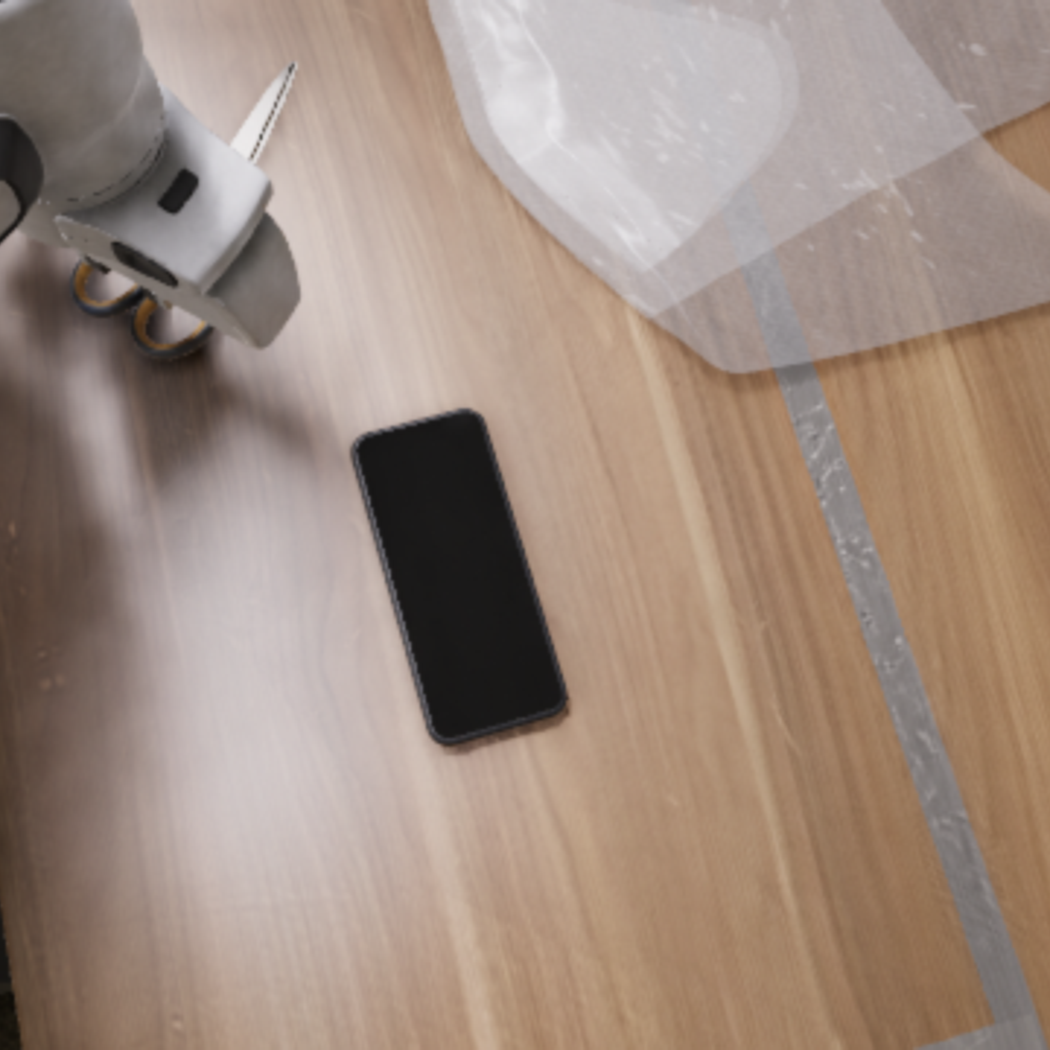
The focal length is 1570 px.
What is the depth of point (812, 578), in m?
0.86
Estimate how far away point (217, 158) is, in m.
0.70
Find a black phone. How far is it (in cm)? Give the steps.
Position in the image: (462, 666)
Edge pixels: (414, 420), (503, 731)
Span in pixels = √((503 - 414)² + (731 - 420)²) = 323 px
Real span ≈ 17.6 cm
Depth = focal length · real span / span in pixels = 1570 · 17.6 / 323 = 85.5 cm
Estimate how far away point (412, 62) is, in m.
0.93
